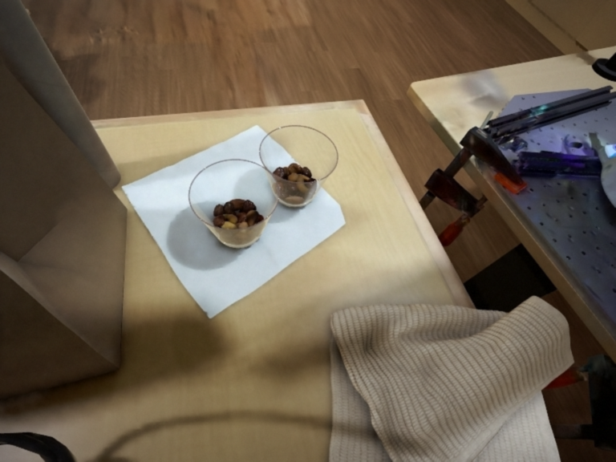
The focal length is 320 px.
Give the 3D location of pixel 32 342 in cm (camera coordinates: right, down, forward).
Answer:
(-18.0, 7.2, 20.6)

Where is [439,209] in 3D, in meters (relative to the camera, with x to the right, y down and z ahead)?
(0.595, -0.096, 1.430)

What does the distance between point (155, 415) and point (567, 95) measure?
77.8 centimetres

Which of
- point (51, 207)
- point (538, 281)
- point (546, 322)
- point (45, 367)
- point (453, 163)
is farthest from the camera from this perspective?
point (538, 281)

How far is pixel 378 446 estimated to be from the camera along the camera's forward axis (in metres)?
0.272

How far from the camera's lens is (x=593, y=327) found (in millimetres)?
363

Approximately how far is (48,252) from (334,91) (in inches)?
69.52

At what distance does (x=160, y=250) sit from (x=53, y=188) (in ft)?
0.378

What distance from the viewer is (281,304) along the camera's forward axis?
1.088 ft

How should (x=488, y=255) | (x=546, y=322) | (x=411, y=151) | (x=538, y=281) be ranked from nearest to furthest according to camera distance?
(x=546, y=322) → (x=538, y=281) → (x=488, y=255) → (x=411, y=151)

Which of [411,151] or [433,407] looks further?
[411,151]

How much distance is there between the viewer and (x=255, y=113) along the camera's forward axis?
480 millimetres

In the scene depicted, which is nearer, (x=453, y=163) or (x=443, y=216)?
(x=453, y=163)

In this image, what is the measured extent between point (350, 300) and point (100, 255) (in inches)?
10.16

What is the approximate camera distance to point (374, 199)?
1.377 feet

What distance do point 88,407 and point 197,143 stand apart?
319mm

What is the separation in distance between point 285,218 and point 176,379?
20.1 centimetres

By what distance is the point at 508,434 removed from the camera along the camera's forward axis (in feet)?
0.947

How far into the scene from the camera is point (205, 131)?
1.472 ft

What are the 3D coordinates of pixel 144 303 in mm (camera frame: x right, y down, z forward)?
(-163, 73, 316)

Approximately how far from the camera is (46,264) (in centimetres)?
27.1

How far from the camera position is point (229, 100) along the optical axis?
5.410 feet

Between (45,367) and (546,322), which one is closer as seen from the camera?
(45,367)
